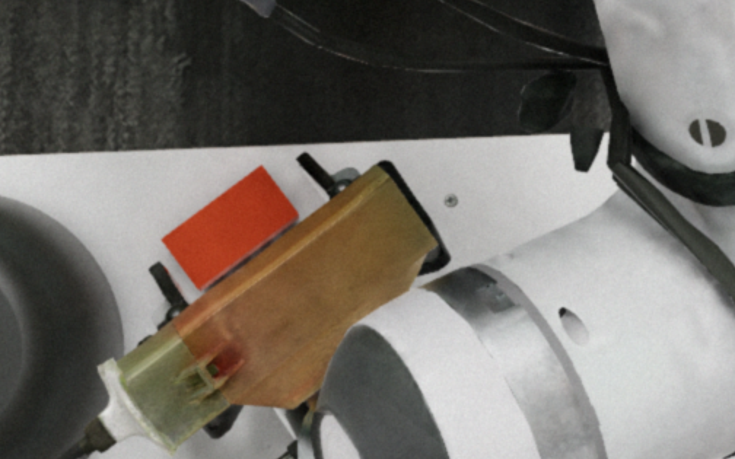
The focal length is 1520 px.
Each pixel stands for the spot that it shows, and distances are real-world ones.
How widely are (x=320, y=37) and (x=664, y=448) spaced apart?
0.181 meters

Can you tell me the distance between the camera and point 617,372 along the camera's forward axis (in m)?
0.479

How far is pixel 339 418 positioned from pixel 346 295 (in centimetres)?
11.0

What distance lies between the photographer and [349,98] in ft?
5.438

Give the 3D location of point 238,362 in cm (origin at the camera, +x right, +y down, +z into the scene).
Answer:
(-5.0, 5.1, 58.7)

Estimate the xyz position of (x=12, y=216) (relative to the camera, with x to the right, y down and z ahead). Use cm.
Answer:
(-17.7, -0.6, 75.2)

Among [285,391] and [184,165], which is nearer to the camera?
[285,391]

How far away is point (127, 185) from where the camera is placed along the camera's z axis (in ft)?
2.610

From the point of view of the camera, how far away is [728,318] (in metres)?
0.489

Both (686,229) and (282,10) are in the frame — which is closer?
(686,229)

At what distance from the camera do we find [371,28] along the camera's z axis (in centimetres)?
166.6

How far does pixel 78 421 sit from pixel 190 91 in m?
0.945

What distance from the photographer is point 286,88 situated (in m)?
1.657

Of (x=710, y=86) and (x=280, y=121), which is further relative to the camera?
(x=280, y=121)

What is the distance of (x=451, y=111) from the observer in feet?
5.445

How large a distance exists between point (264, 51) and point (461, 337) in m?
1.212

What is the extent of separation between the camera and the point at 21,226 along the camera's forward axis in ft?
2.450
